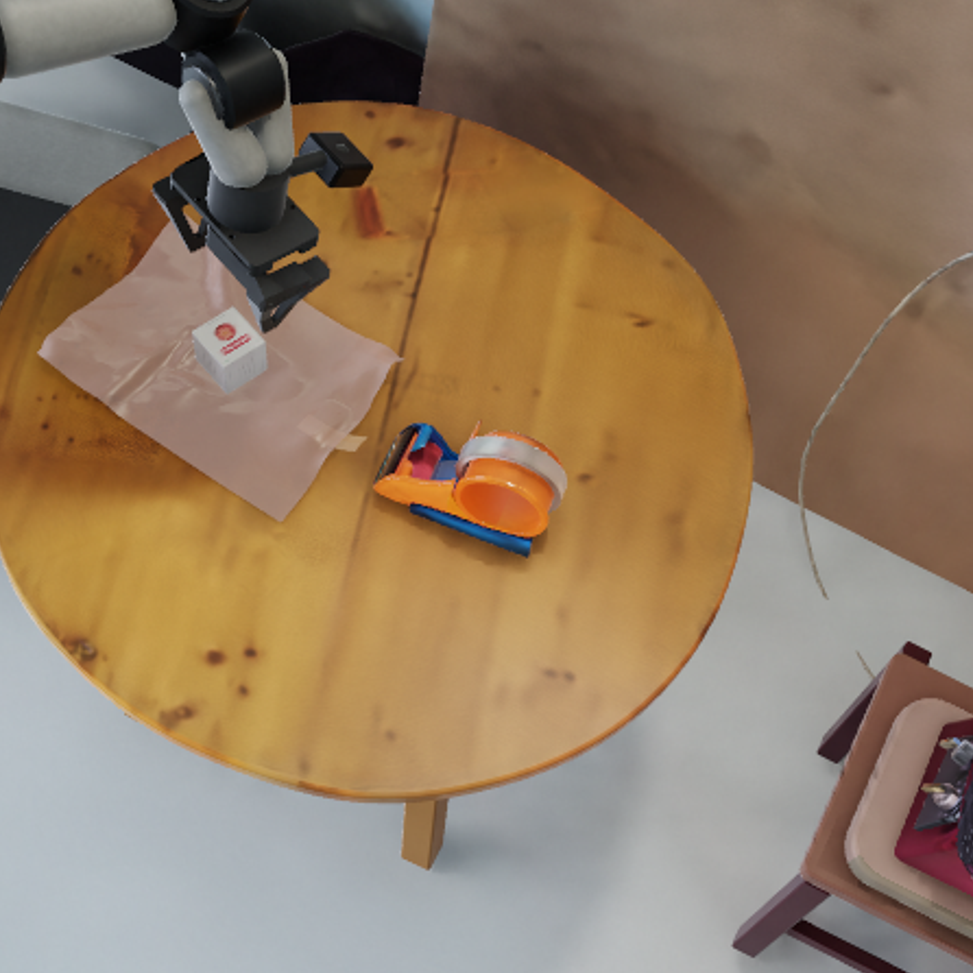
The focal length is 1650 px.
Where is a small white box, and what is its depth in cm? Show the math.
Location: (227, 337)
Edge pixels: (206, 323), (254, 377)
Apparent span = √((254 - 206)² + (377 - 323)²) = 72 px
Physical span ≈ 6.0 cm
Distance from the camera = focal length × physical span / apparent span = 1650 × 6.0 / 72 = 137.5 cm
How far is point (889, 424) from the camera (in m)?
1.901
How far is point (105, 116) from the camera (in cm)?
214.9
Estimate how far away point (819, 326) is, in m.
1.826
